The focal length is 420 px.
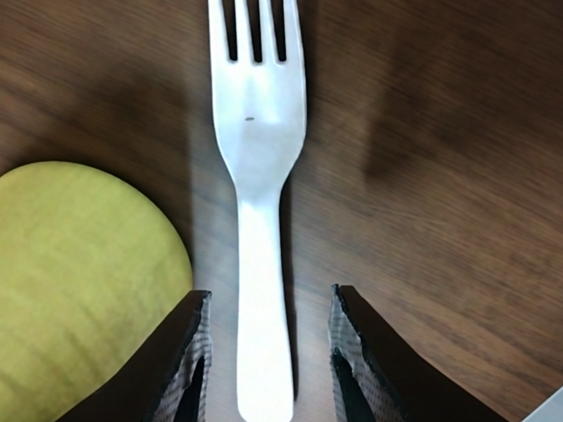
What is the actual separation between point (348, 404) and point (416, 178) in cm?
6.2

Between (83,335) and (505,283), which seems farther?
(505,283)

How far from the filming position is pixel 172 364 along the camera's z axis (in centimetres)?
6.4

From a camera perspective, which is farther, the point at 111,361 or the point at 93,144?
the point at 93,144

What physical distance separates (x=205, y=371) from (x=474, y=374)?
104 mm

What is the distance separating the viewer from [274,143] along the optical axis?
111mm

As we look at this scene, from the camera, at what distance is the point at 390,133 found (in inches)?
4.38

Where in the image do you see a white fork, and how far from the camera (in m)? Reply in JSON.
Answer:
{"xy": [252, 147], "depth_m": 0.112}

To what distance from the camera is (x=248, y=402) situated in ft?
0.510

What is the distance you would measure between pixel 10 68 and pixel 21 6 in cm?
1.8

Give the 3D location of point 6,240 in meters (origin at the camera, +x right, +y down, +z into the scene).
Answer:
(-0.063, 0.007, 0.095)

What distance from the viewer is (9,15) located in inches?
4.26

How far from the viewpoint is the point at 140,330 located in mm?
110

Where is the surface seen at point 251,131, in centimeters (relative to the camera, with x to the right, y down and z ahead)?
(-0.8, -2.1, 11.2)

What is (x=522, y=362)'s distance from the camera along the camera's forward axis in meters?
0.142

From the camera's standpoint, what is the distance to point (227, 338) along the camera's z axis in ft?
0.499

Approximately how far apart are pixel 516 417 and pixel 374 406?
12.4 cm
